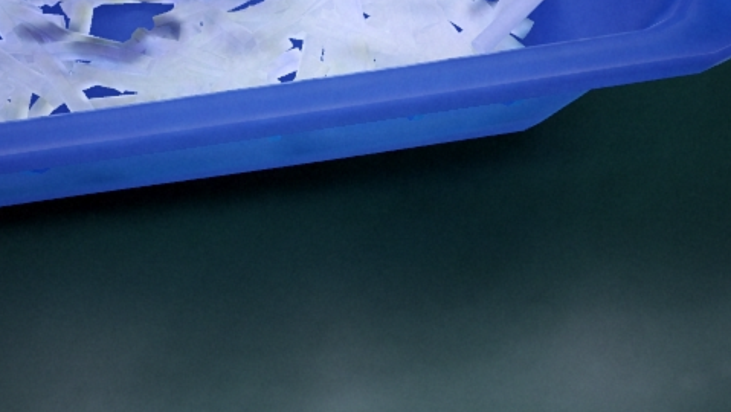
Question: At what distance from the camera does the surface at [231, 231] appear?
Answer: 14.6 centimetres

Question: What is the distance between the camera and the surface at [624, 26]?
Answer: 11.1 centimetres

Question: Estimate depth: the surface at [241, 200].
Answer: 14.7 centimetres

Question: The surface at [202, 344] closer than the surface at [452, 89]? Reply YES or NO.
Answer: NO

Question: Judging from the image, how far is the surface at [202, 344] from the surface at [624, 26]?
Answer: 11.2 centimetres

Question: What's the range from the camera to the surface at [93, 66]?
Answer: 13.5 centimetres

